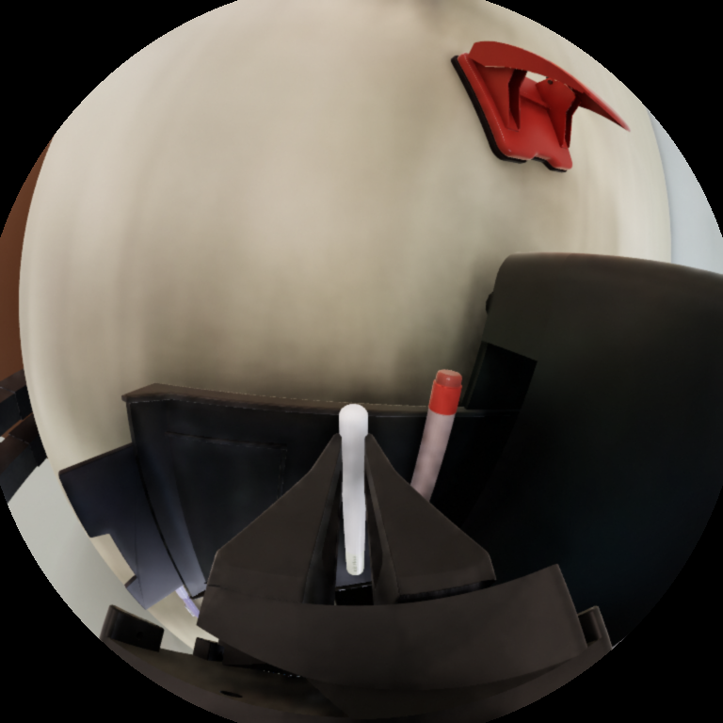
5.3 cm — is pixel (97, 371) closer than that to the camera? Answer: no
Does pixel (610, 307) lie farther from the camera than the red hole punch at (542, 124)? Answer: no
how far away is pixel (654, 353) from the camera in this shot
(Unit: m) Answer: It's about 0.044 m away.
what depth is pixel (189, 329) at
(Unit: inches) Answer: Looks like 4.1 in.
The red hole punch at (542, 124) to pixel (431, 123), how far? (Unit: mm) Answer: roughly 110 mm
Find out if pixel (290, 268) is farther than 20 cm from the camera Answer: no
